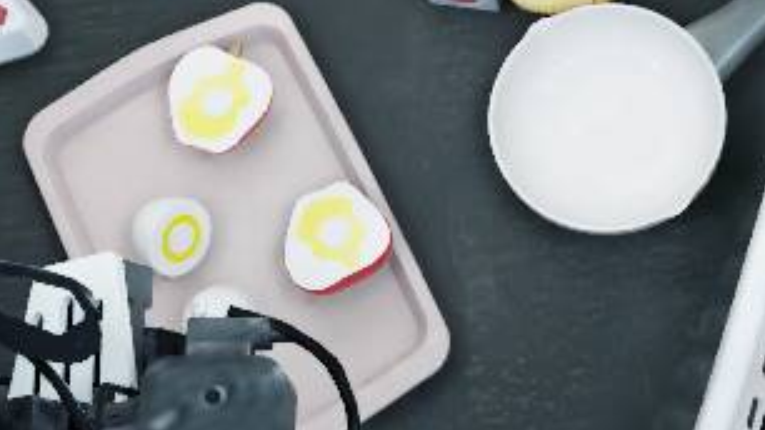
* **the toy apple at (328, 253) width, estimated:** 0.05 m
* **range to the pan at (608, 133):** 1.14 m
